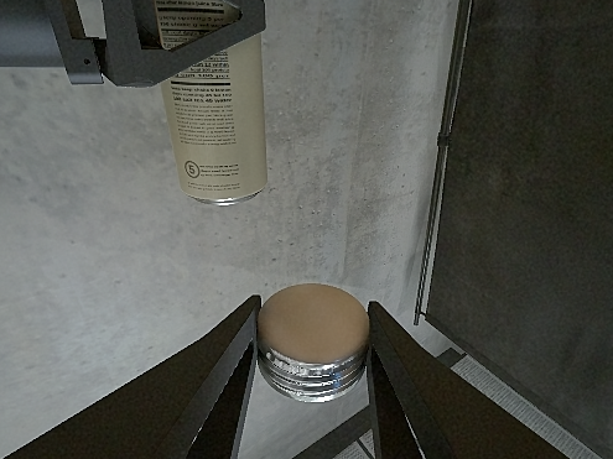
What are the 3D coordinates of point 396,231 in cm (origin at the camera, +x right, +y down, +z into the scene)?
(28.9, 1.0, 105.2)

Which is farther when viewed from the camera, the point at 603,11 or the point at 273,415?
the point at 273,415

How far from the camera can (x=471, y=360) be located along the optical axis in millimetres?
1716

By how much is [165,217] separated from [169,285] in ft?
0.500

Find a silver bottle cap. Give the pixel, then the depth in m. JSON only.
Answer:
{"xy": [305, 323], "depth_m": 0.106}

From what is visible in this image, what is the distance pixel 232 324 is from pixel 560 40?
0.755 m

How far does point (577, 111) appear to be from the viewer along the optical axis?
0.574 m

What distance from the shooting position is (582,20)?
542 millimetres

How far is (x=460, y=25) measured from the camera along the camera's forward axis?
27.95 inches

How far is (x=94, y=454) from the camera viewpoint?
0.044 metres

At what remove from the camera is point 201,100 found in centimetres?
20.3

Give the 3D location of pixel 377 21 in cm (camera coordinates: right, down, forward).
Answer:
(14.4, -42.1, 68.3)

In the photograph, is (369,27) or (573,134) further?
(369,27)

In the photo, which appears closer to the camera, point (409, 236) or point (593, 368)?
point (593, 368)

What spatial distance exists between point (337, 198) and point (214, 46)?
0.669 meters

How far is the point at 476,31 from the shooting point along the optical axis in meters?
0.698

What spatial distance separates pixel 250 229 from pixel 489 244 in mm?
559

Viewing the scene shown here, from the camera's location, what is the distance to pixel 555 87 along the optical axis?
59.4 centimetres
